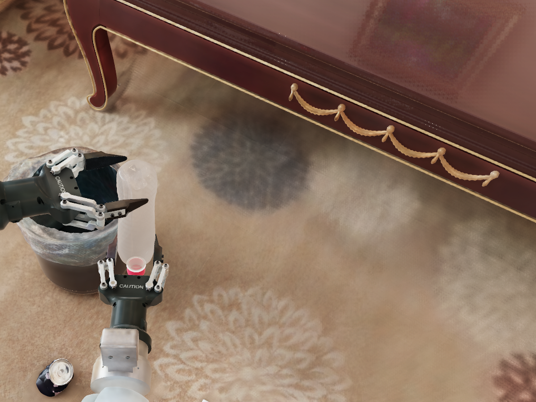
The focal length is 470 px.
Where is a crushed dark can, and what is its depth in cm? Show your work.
Position in the image: (47, 381)
Opposite edges: (40, 392), (70, 362)
Apparent size = sqrt((70 - 40)^2 + (392 - 362)^2) = 42 px
Actual size ≈ 9.5 cm
Distance = focal length * actual size / apparent size = 470 * 9.5 / 42 = 106.3 cm
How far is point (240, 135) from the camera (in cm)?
146.0
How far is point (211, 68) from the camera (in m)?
1.109
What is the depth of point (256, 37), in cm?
96.4
